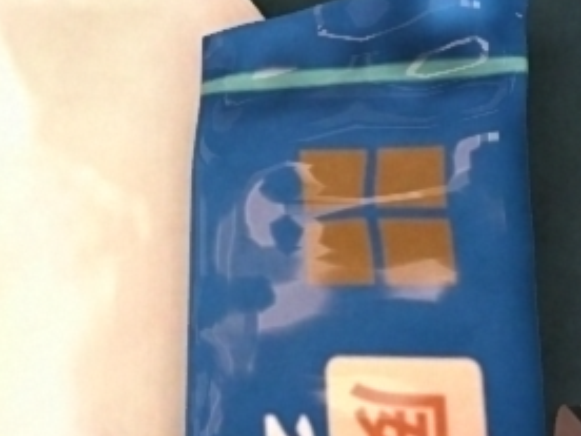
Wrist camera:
The 3D distance between the spot at pixel (405,373) and the spot at pixel (441,236) comes to 0.020 m.
The 3D distance between the spot at pixel (379,411) and the spot at pixel (264,213) comes to 0.033 m.
The 3D distance between the spot at pixel (217,45) and the spot at pixel (102,226) comes to 0.034 m.
The distance between the camera and the spot at pixel (379,20) comes out to 0.239 m.
The spot at pixel (264,213) sits 0.233 m from the camera.
The distance between the camera and the spot at pixel (102,226) comes out to 0.251 m.
Measured from the camera, the spot at pixel (217,45) is 0.245 m away.
Seen from the camera, the spot at pixel (379,411) lies at a depth of 0.228 m.
